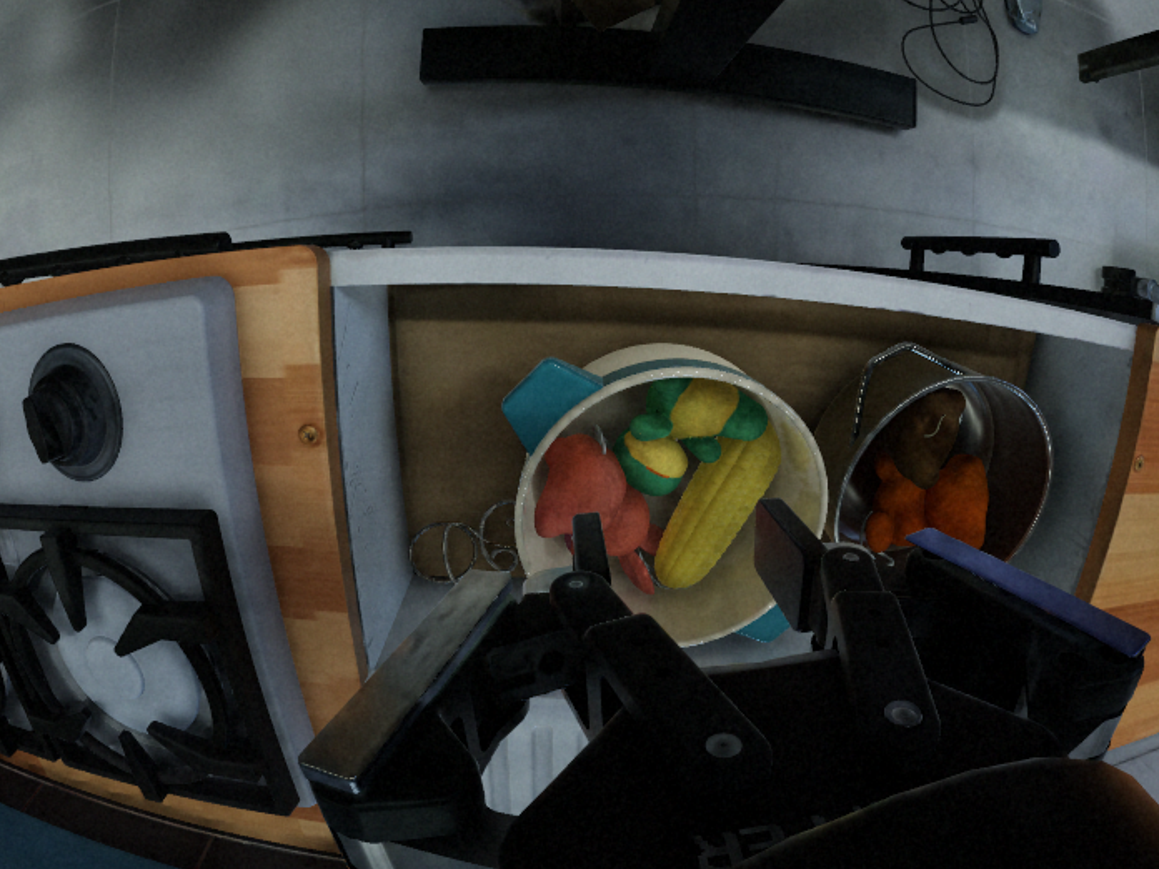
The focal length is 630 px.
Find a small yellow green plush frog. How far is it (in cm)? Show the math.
Location: (653, 460)
Edge pixels: (619, 462), (738, 389)
Size in the image = √((738 - 619)² + (462 - 389)²) = 140 px
True size ≈ 5.8 cm
Distance from the camera = focal length × true size / size in the image = 630 × 5.8 / 140 = 26.1 cm
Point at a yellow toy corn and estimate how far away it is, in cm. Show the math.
Location: (736, 496)
Edge pixels: (688, 485), (745, 520)
Size in the image = √((745 - 688)² + (520 - 485)²) = 67 px
True size ≈ 3.1 cm
Distance from the camera = focal length × true size / size in the image = 630 × 3.1 / 67 = 29.1 cm
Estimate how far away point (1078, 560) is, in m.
0.242
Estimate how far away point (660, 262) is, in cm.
19.2
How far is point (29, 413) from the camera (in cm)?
15.1
